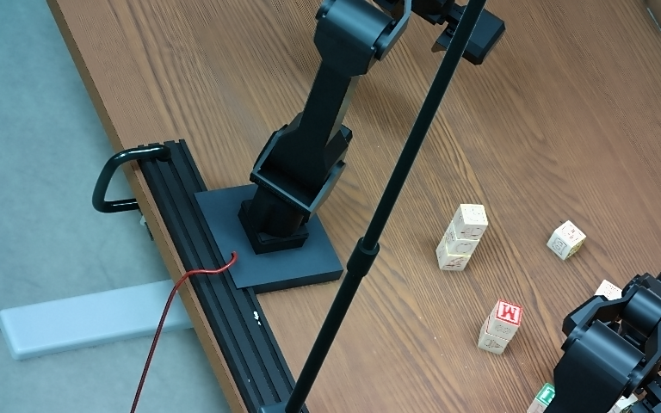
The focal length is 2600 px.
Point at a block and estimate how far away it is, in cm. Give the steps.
Pixel: (455, 246)
Edges: (445, 232), (472, 253)
Size in the image = sqrt((472 - 445)**2 + (253 - 232)**2) = 34 px
Actual size ~ 4.1 cm
Depth = focal length * actual size / size in the image = 2600 * 4.1 / 34 = 313.5 cm
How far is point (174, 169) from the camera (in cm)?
307.9
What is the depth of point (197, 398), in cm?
381.9
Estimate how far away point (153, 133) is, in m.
3.122
